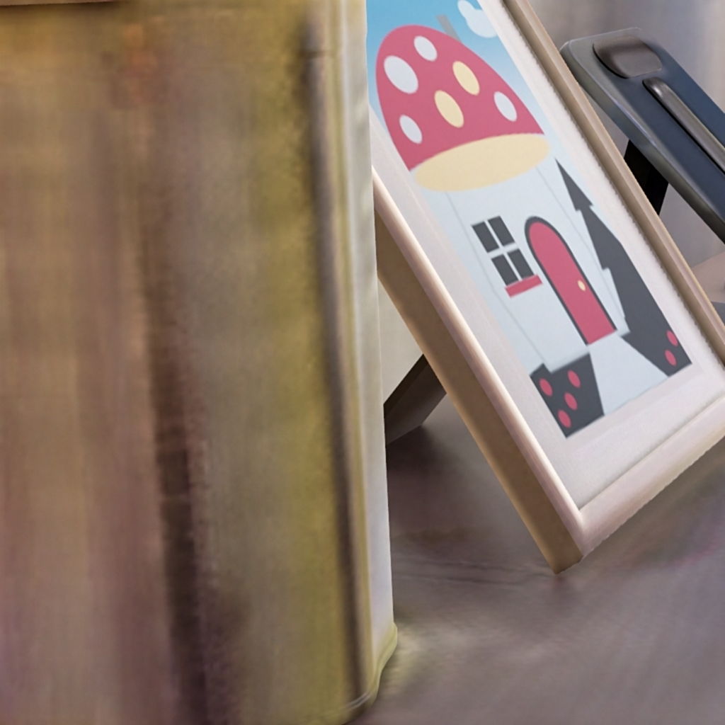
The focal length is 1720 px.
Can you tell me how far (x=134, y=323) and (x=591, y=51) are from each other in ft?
1.080

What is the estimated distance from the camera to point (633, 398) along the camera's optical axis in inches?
19.42

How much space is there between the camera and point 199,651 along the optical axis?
13.24 inches

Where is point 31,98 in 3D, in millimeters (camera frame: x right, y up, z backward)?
(-60, 48, -311)

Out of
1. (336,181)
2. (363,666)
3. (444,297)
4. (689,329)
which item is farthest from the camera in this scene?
(689,329)

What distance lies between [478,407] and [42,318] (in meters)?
0.143

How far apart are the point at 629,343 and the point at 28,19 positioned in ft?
0.820

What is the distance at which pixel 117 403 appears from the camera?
323 mm

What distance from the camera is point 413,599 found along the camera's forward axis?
0.422 meters

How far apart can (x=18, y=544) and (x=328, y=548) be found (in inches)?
2.44

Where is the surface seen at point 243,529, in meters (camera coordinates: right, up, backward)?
(-0.023, -0.033, -0.337)

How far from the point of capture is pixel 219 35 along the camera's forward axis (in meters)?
0.313

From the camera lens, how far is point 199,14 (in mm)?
310

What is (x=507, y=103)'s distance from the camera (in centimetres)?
52.3

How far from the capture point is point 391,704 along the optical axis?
36.8cm

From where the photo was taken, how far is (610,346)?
0.498m

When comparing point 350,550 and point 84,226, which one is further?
point 350,550

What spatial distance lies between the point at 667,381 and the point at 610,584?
10.6 centimetres

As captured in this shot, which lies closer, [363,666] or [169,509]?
[169,509]

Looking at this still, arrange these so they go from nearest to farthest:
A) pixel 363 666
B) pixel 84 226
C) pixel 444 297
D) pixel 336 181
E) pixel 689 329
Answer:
1. pixel 84 226
2. pixel 336 181
3. pixel 363 666
4. pixel 444 297
5. pixel 689 329

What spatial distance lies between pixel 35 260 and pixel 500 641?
0.146 m

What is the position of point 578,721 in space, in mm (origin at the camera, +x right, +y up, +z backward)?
(45, -74, -356)

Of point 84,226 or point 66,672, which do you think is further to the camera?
point 66,672
